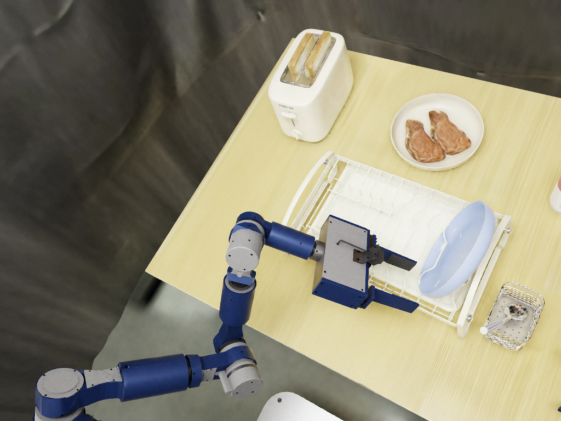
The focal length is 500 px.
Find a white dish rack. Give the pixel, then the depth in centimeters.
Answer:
(314, 170), 110.3 centimeters

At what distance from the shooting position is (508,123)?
117.8 cm

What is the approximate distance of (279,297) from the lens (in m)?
1.136

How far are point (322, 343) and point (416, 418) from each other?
2.519ft

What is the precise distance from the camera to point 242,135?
1366 millimetres

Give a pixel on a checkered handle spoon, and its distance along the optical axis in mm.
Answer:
[515,308], 977 mm

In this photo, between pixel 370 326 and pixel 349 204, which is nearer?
pixel 370 326

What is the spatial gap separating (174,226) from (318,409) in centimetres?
63.4

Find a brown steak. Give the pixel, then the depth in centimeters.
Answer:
(440, 126), 118.9 centimeters

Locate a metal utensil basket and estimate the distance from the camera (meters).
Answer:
[512,332], 0.966 meters

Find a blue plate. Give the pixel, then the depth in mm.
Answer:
[474, 228], 986 mm

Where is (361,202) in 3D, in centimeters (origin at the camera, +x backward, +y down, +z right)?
(-114.0, -1.8, 18.6)

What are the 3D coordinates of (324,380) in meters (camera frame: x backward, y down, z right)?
(-1.747, 0.597, 0.155)

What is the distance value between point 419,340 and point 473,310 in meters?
0.123

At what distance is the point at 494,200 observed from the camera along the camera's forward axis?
3.628 feet

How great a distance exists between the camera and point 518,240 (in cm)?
105.5

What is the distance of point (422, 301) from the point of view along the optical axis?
105.2 cm

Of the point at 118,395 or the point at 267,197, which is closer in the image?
the point at 118,395

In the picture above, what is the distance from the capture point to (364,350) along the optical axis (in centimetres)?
103.9

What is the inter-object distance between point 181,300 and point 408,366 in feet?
4.002

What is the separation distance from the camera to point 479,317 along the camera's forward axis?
100.9 cm

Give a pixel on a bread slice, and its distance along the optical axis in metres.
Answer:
[325, 37], 1.175 metres

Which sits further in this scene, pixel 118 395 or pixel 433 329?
pixel 433 329
